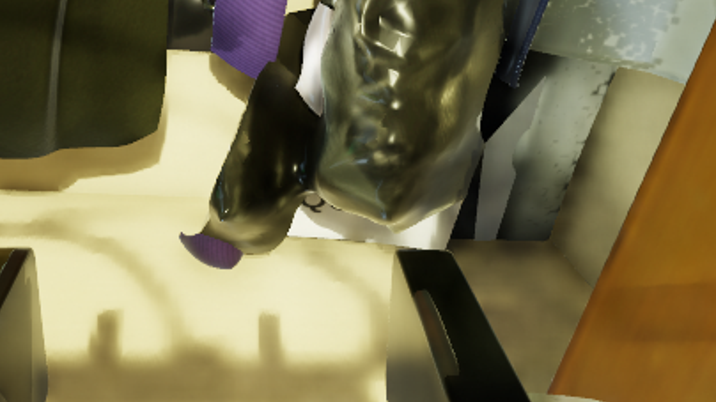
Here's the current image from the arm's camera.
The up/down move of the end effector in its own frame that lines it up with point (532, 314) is 114 millimetres down.
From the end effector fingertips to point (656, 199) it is 102 millimetres.
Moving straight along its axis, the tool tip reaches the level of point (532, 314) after 194 millimetres.
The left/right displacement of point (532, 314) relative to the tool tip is 115 millimetres right.
